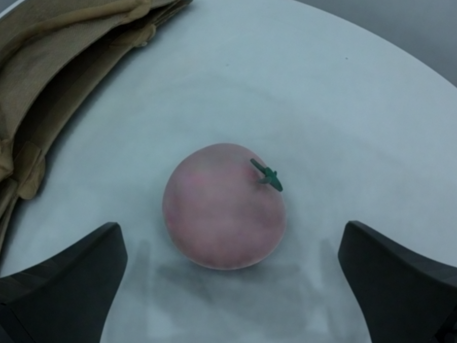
(1) Does a 10cm opening suffice to grasp the round pinkish-red toy across its width?
Solution: Yep
